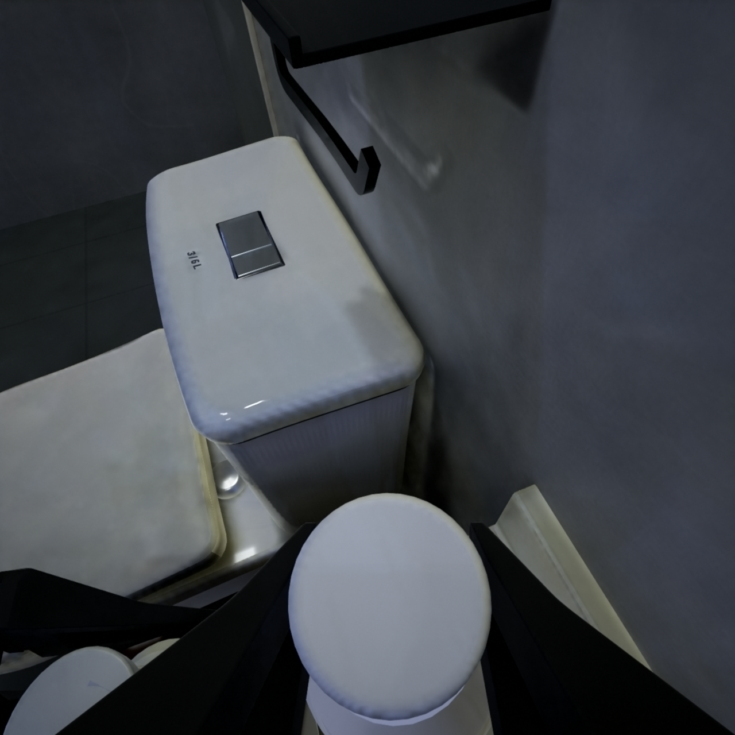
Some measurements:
Estimate depth: pixel 42,324. -> Maybe 127.5cm.
The white capped bottle at 371,595 — depth? -> It's about 6.5cm away.
I'm trying to figure out how much farther back the white toilet tank lid at 328,343 is than pixel 0,656. Any idea? -> It's 18.6cm farther away.
What distance separates pixel 211,127 from the camera? -> 154.6cm from the camera.
